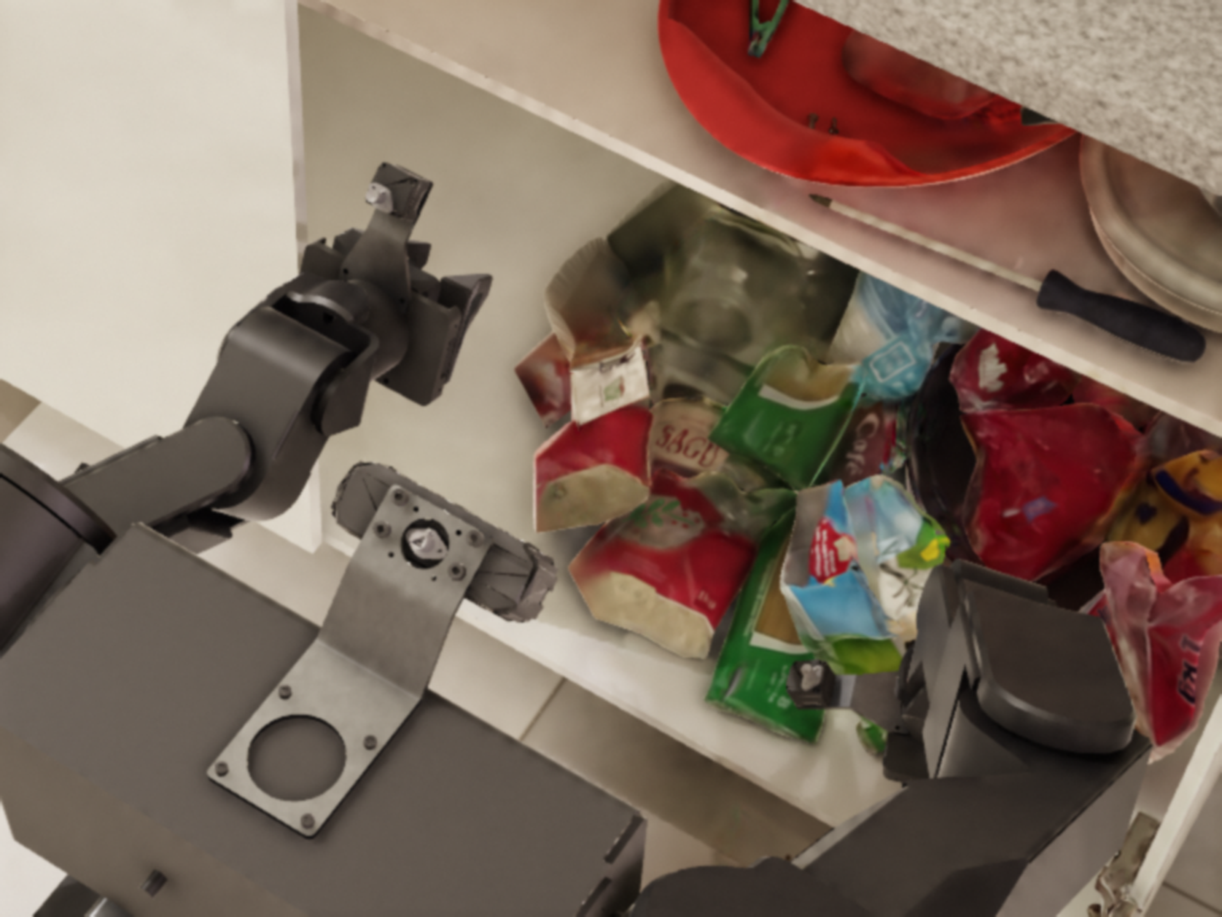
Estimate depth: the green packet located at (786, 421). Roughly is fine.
1.9 meters
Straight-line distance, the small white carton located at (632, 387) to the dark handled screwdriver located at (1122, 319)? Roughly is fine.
0.4 meters
